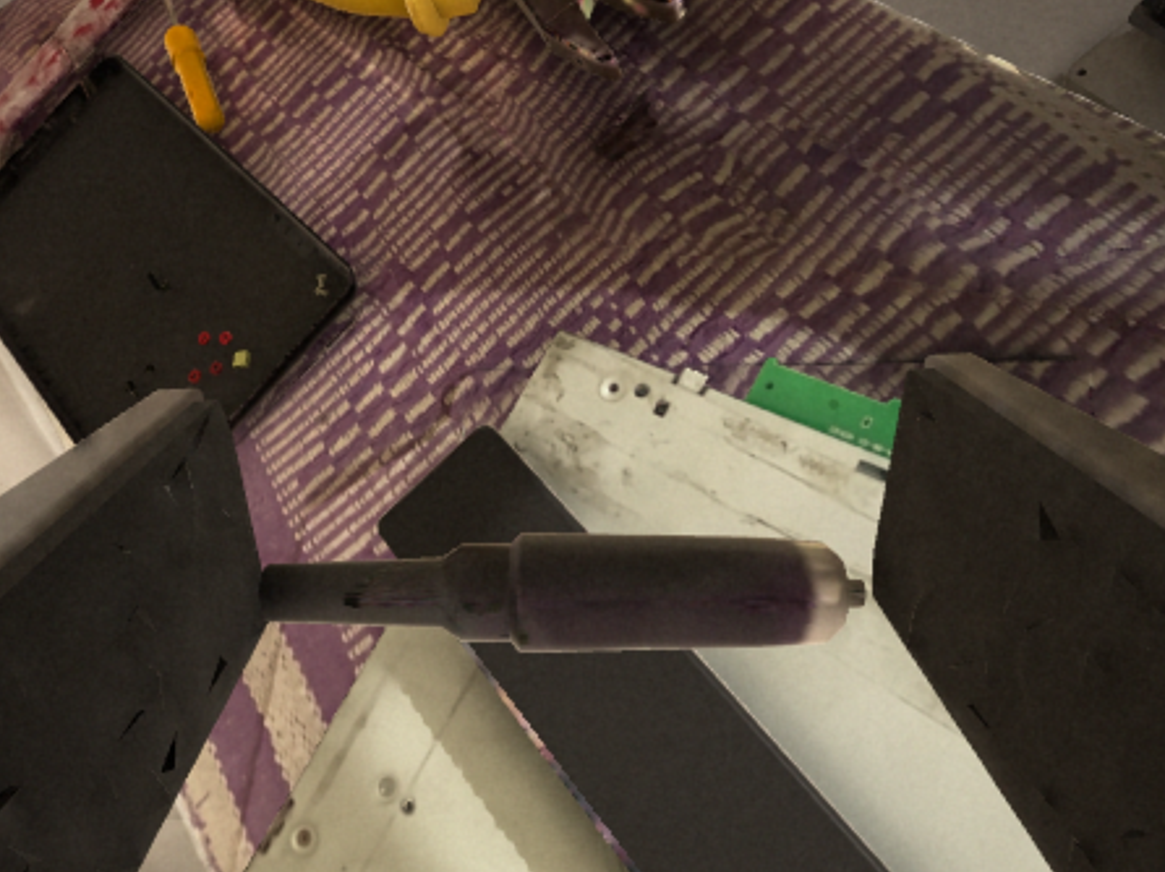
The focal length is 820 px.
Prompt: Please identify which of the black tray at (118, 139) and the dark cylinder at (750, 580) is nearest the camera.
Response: dark cylinder

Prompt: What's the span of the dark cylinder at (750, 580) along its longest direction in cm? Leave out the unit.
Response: 6

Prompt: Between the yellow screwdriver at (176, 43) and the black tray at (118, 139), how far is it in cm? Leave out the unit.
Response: 5

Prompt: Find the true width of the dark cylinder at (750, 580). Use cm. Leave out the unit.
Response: 1

